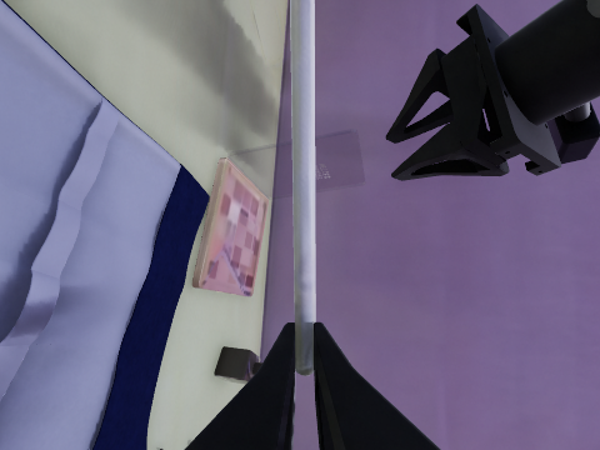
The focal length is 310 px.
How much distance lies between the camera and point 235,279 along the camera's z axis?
29.6 cm

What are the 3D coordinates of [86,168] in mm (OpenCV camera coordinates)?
(-98, -26, 143)

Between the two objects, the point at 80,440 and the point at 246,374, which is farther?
the point at 246,374

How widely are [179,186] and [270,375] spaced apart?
0.556 feet

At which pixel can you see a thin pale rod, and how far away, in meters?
(303, 23), 0.091 meters

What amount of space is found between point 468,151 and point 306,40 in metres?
0.141

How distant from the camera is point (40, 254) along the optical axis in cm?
12.2

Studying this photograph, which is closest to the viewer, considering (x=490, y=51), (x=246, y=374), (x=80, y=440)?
(x=80, y=440)

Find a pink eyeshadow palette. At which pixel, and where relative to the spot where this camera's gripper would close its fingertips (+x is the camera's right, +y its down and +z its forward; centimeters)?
(273,163), offset (-2.7, -9.7, 17.8)

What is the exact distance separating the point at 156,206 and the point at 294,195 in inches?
5.15

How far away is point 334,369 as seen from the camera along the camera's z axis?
0.242 feet

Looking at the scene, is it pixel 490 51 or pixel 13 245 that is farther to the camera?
pixel 490 51

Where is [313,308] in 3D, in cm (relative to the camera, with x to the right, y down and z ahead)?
(0.5, 2.9, 10.6)

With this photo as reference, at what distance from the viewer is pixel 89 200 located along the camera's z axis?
6.07 inches

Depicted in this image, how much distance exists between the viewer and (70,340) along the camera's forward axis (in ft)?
0.481

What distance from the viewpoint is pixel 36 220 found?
0.129m

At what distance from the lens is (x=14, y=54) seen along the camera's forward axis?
118 millimetres

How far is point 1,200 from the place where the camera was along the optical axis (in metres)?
0.118

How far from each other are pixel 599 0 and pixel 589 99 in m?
0.048
